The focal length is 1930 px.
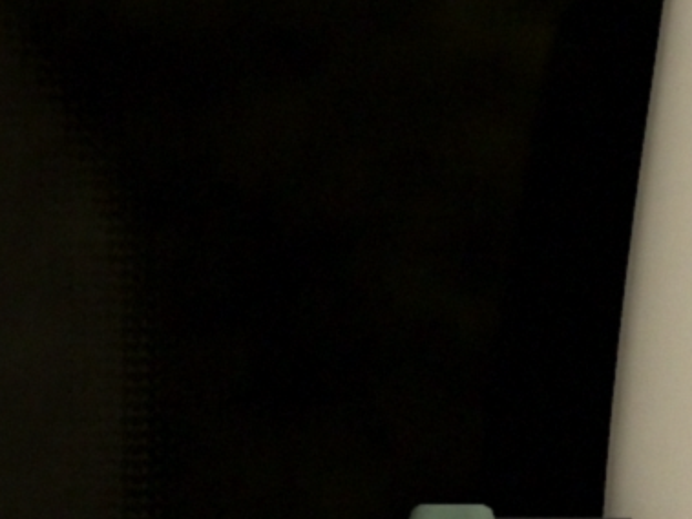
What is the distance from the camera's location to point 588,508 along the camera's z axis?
13.2 cm

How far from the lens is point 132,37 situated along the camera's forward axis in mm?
149

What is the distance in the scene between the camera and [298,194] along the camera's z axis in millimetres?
143

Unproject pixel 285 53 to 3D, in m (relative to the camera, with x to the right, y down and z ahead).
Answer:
(-0.005, -0.015, 0.147)

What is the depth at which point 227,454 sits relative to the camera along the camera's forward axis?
0.135 meters

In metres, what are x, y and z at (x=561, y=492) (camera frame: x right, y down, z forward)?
(0.015, 0.016, 0.133)

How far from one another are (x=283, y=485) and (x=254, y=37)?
0.116ft

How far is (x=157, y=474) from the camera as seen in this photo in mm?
135

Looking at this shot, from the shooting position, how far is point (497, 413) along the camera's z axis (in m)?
0.135

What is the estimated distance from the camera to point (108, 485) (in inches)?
5.32

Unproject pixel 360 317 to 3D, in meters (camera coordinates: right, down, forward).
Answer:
(0.001, 0.004, 0.139)

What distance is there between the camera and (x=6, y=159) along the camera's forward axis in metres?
0.145

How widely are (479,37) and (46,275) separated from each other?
3.7 centimetres

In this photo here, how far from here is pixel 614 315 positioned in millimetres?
137
